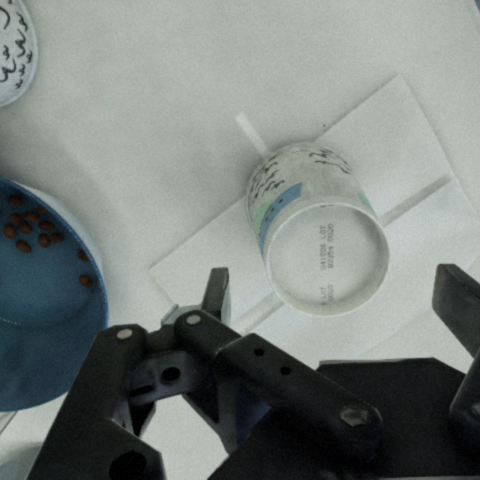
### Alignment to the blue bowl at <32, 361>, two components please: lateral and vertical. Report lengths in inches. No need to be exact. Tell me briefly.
About 8 in to the left and 5 in down.

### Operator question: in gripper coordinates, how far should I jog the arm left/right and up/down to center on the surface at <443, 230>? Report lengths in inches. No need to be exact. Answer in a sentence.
Aligning the claw with the surface at <443, 230> in gripper coordinates takes 4 in to the right and 1 in down.

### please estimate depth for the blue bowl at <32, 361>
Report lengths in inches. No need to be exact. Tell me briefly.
Around 12 in.

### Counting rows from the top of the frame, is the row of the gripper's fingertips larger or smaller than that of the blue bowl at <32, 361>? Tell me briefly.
The row number is smaller for the gripper's fingertips.

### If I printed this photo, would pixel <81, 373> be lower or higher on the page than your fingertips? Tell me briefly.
In the photo, pixel <81, 373> appears lower than the fingertips.

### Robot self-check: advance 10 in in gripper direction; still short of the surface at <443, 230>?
no

